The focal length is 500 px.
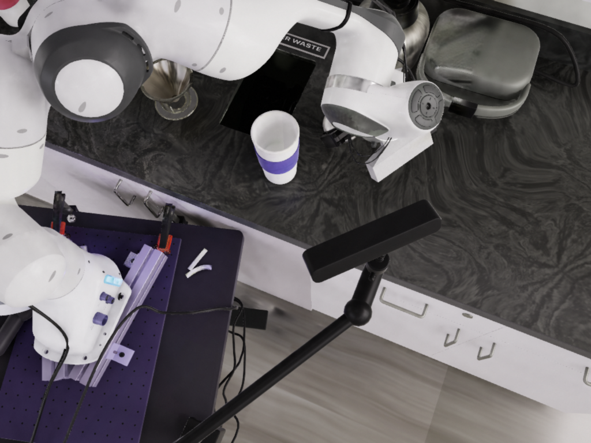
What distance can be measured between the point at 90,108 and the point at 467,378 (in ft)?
5.159

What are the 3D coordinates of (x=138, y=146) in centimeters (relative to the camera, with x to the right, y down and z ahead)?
(-33.8, -16.2, 108.8)

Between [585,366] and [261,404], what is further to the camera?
[261,404]

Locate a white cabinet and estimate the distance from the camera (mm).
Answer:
(492, 360), 1338 mm

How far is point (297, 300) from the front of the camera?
1.714 meters

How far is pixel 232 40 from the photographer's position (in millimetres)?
599

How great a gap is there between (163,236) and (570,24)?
96.7 centimetres

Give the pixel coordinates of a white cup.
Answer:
[281, 139]

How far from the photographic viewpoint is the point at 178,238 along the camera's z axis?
44.75 inches

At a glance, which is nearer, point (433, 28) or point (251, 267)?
point (433, 28)

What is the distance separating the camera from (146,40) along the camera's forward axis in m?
0.567

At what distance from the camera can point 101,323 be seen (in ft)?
3.145

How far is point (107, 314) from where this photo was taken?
1.010 m

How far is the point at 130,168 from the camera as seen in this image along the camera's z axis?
3.513 feet

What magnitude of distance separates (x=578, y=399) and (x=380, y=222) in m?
1.084

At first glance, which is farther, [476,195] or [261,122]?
[476,195]

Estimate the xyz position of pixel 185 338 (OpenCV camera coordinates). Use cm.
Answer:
(-23.3, 24.8, 107.1)

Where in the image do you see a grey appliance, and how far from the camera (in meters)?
(471,64), 1.017 meters

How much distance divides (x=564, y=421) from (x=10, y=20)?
78.05 inches

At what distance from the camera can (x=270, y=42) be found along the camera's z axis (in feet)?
2.080
